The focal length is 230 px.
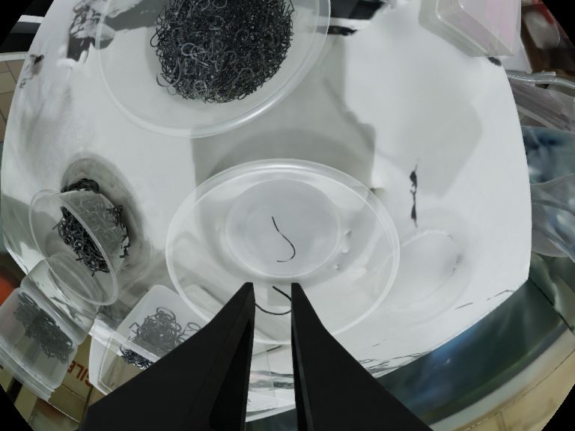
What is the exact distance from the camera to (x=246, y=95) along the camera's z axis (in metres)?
0.10

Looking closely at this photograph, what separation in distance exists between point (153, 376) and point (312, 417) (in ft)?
0.10

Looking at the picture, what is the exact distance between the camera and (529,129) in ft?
0.57

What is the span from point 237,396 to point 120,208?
0.475ft

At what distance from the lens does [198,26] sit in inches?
3.32

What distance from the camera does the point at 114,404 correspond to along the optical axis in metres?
0.02

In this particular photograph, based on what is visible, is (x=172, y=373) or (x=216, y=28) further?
(x=216, y=28)

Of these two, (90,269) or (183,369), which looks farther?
(90,269)

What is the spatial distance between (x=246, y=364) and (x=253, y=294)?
29 mm

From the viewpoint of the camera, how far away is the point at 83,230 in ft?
0.40

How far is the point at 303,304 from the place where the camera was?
7.0 cm

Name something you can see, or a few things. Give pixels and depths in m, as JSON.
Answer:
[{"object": "clear container", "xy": [52, 325], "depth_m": 0.107}]

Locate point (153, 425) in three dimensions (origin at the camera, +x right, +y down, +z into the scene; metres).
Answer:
(-0.022, 0.034, 0.021)

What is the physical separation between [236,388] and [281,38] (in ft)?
0.50

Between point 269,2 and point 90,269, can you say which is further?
point 90,269

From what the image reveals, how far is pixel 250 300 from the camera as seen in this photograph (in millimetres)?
82

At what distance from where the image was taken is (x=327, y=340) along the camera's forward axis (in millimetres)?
50

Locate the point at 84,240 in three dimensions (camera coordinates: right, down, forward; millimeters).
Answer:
(-156, 19, 127)
